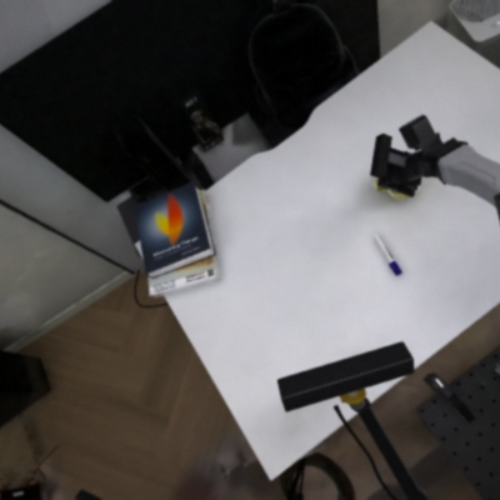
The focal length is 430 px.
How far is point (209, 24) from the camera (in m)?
1.30
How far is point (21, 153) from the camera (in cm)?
133.1
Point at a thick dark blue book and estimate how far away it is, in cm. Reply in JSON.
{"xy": [176, 216], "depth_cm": 126.4}
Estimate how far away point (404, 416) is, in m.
1.65
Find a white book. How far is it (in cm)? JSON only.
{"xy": [161, 284], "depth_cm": 124.7}
